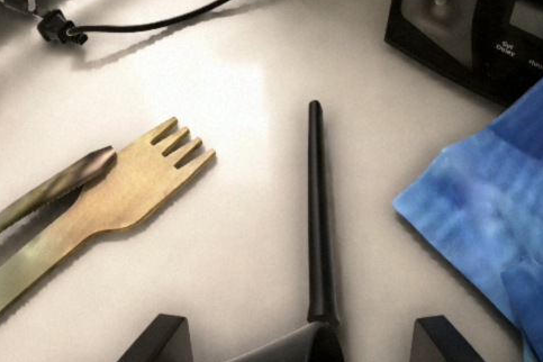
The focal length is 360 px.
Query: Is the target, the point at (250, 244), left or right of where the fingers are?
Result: left
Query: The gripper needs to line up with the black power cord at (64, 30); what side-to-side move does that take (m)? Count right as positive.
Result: -0.129
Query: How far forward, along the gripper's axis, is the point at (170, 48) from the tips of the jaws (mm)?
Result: 82
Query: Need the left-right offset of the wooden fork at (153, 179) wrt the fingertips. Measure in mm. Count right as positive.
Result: -48
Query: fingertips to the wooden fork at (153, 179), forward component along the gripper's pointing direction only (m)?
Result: 0.033
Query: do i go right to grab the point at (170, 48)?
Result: No.
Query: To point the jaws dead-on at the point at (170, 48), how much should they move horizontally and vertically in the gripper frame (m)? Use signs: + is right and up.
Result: -0.063, 0.096
